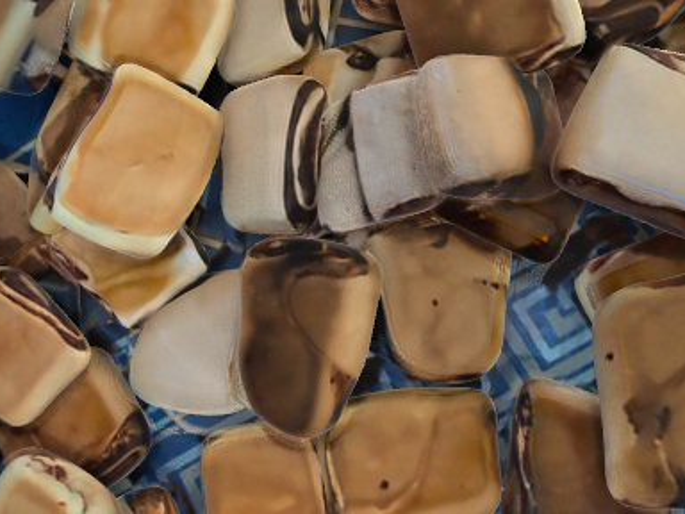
What is the depth value of pixel (450, 79)?
approx. 432 mm

What is the distance between pixel (450, 79) and the pastry at (29, 366), measured point to point?
approx. 353 mm

Please determine how far apart pixel (127, 423) and pixel (189, 377) are.
approx. 70 mm

